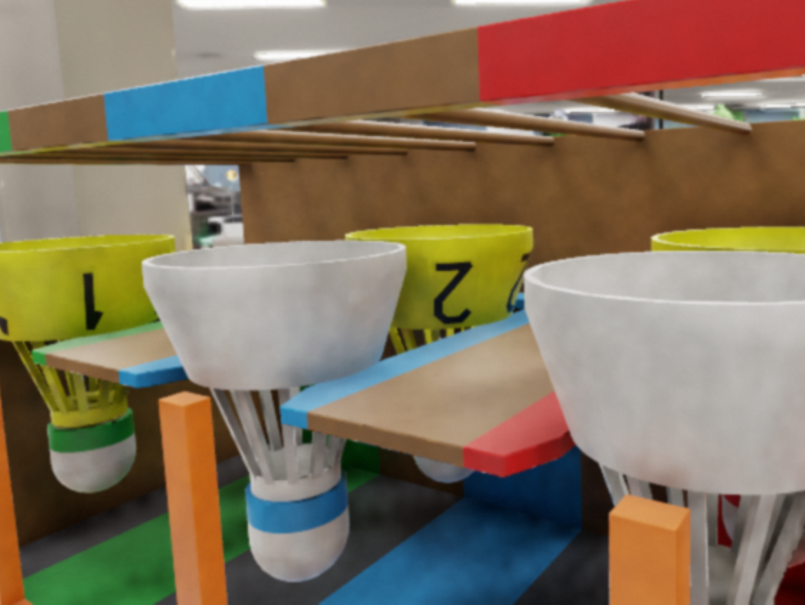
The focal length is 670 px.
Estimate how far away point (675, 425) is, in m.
0.096
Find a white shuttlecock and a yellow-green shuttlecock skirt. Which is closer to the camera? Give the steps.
White shuttlecock: at (249, 308), depth ≈ 14.8 cm
Yellow-green shuttlecock skirt: at (47, 308), depth ≈ 21.3 cm
Depths: 14.8 < 21.3
Closer to the camera: white shuttlecock
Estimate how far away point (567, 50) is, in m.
0.100
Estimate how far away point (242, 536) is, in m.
0.282
